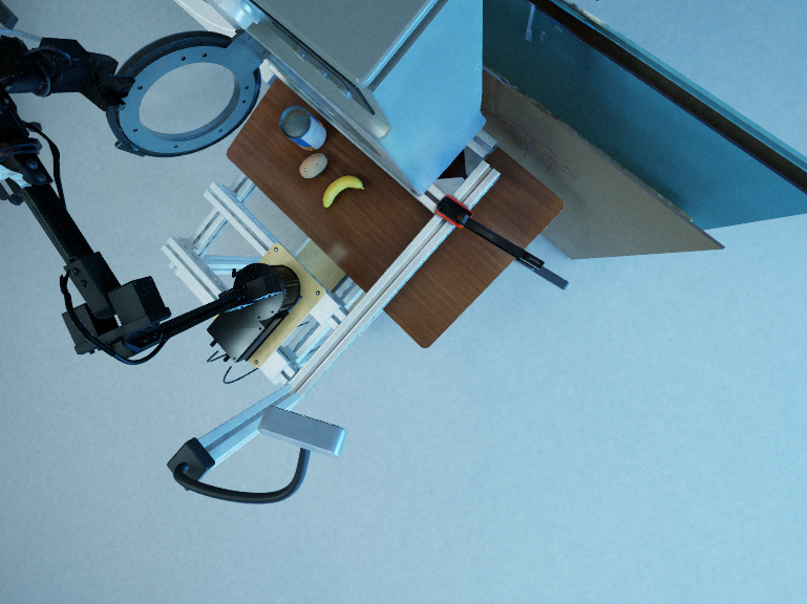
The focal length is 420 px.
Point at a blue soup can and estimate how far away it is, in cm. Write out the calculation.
Pixel: (308, 130)
Edge pixels: (283, 111), (322, 145)
Span in pixels = √((322 - 283)² + (145 - 111)²) = 52 px
Actual span ≈ 10.0 cm
Distance = focal length × actual span / span in pixels = 420 × 10.0 / 52 = 80.8 cm
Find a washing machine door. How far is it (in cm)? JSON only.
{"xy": [206, 84], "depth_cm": 66.7}
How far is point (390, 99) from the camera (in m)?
0.36
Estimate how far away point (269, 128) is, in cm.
88.5
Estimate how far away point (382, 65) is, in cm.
32.3
